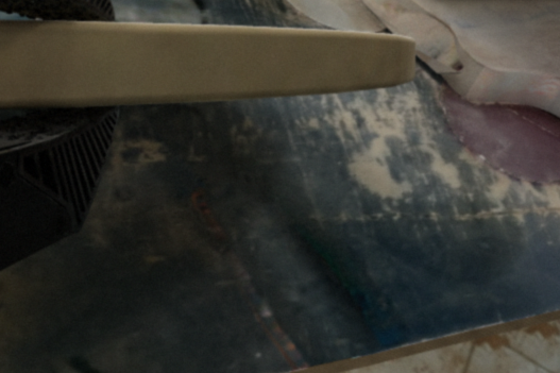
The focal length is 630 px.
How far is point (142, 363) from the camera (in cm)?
31.8
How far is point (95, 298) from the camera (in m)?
0.334
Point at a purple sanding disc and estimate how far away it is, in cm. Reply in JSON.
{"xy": [526, 135], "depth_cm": 51.4}
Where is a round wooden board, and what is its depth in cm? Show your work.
Position in the image: (180, 62)
Opposite edges: (193, 24), (193, 101)
Size in pixels = 101 - 24 = 77 px
Actual size ~ 2.2 cm
Distance = focal length * actual size / size in pixels = 630 * 2.2 / 77 = 18.0 cm
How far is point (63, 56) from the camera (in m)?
0.158
